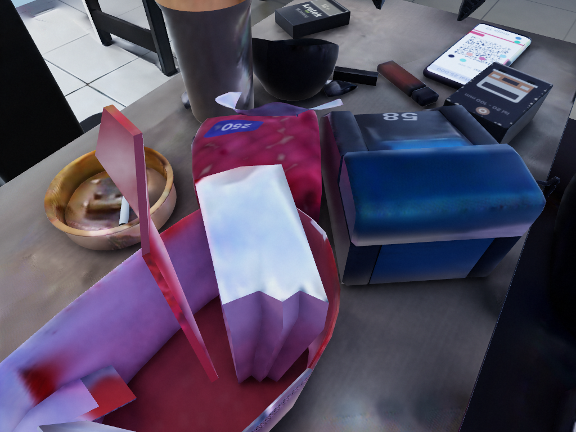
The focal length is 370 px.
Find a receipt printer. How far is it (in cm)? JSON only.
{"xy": [445, 194], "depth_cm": 20.7}
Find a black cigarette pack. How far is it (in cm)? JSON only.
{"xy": [297, 16], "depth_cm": 48.7}
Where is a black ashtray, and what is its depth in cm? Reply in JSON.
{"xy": [284, 68], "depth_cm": 35.7}
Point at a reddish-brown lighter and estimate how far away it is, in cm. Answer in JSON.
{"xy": [420, 90], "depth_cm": 39.5}
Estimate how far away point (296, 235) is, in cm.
15.6
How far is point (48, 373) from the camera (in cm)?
16.4
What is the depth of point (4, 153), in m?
0.556
